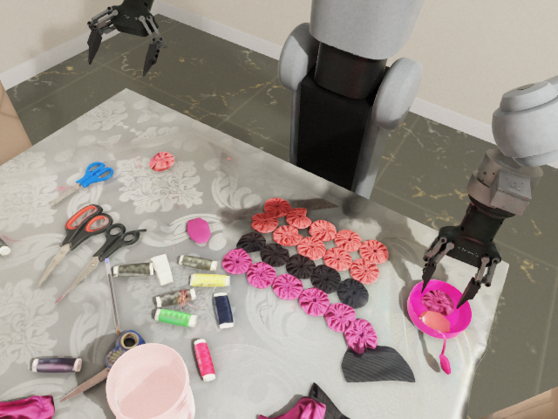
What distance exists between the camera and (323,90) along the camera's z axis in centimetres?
92.7

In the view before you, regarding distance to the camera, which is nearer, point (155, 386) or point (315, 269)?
point (155, 386)

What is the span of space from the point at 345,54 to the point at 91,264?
0.575 metres

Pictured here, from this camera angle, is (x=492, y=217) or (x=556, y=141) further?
(x=492, y=217)

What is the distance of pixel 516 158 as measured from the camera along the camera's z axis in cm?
58.9

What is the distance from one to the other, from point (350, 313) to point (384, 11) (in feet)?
1.611

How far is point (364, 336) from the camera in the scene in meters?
0.690

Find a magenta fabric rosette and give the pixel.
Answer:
[446,303]

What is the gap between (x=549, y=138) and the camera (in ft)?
1.781

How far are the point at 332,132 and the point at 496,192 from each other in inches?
19.28

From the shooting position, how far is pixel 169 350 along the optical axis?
21.38 inches

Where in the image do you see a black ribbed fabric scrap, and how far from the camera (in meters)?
(360, 367), 0.660 meters

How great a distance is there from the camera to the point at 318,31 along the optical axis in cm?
83.8

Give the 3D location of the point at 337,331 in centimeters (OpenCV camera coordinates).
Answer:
(8.9, 18.4, 69.6)

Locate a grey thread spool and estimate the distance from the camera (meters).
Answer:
(172,301), 0.691 meters

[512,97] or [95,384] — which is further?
[95,384]

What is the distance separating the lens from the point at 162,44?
0.836 m

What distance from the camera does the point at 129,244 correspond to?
0.770m

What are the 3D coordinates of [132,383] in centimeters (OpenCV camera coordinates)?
(-19.0, 22.5, 59.5)

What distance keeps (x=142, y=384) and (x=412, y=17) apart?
0.734m

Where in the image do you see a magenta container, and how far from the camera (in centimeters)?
(417, 308), 74.0 centimeters

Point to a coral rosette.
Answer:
(158, 164)
